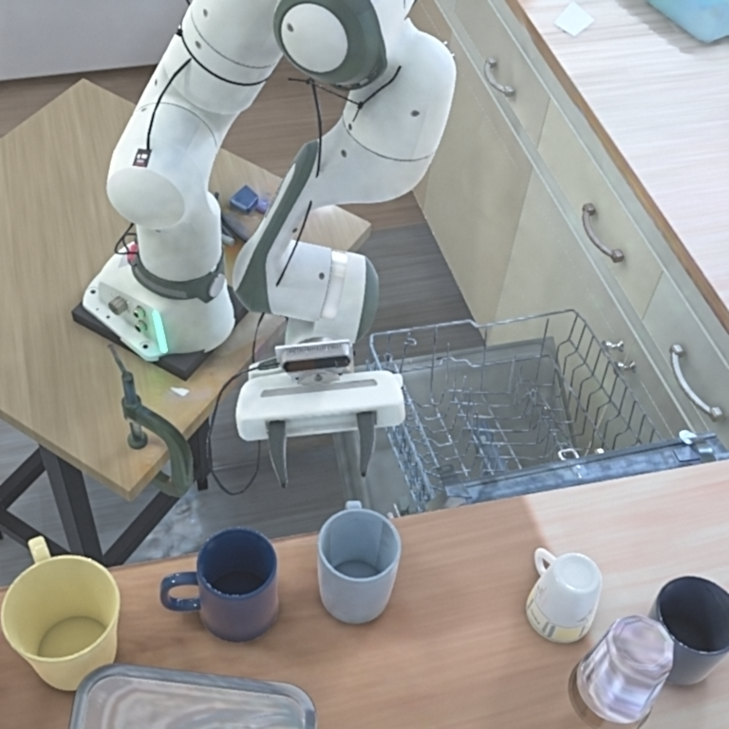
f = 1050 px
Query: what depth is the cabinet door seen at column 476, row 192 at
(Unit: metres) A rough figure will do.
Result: Maybe 2.3 m.
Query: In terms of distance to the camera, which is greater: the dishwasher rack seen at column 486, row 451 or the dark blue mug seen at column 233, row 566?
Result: The dishwasher rack lies farther out.
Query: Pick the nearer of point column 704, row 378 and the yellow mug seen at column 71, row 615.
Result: The yellow mug seen at column 71, row 615, it seems.
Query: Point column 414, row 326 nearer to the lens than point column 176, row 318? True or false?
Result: false
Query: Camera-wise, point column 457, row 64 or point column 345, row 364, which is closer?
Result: Point column 345, row 364.
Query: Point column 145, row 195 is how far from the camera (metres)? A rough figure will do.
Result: Maybe 1.2 m.
